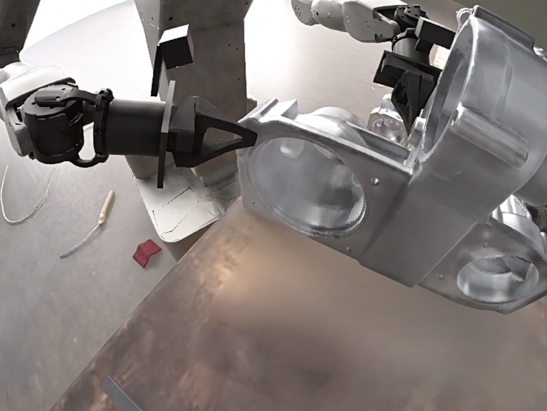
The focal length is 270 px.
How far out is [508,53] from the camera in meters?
0.093

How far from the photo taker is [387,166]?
0.226 metres

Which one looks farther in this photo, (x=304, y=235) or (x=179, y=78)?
(x=179, y=78)

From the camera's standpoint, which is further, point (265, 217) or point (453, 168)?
point (265, 217)

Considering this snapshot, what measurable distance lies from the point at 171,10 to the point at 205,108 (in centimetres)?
25.7

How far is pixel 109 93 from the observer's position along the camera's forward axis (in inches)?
8.08

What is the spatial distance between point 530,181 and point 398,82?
0.235 metres

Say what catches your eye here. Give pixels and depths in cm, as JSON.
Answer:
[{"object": "flat grey metal bar", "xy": [124, 400], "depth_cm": 22.7}, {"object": "silver metal casting", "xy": [413, 232], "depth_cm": 25.8}]

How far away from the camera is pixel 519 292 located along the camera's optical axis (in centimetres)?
23.9

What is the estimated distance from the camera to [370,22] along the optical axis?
1.203ft

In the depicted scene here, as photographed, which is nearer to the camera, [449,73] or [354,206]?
[449,73]

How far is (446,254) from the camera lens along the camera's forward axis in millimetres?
265

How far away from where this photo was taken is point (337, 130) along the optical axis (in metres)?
0.268

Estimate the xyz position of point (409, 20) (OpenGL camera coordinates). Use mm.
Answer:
(211, 288, -307)

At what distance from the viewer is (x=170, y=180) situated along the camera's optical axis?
0.787m

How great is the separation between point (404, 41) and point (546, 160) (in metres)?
0.289

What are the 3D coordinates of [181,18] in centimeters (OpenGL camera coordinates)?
(-15.6, 32.0, -35.9)

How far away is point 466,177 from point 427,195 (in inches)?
2.47
